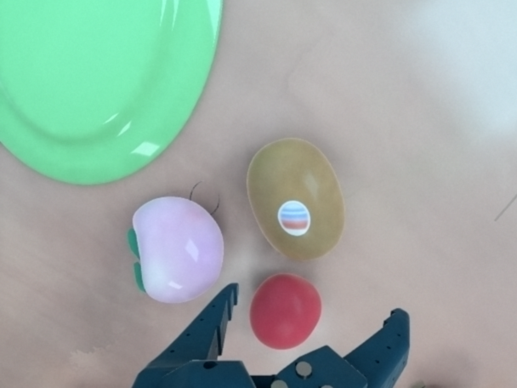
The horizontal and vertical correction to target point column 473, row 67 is 0.142 meters to the right and 0.124 meters up.
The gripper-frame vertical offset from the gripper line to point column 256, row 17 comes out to 0.153 meters up.
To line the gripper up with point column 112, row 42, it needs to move 0.090 meters to the left.
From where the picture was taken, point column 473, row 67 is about 0.196 meters away.
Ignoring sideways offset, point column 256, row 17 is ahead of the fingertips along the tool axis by 0.065 meters.
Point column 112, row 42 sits 0.167 meters from the camera.
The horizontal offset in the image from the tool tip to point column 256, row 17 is 0.007 meters to the left.
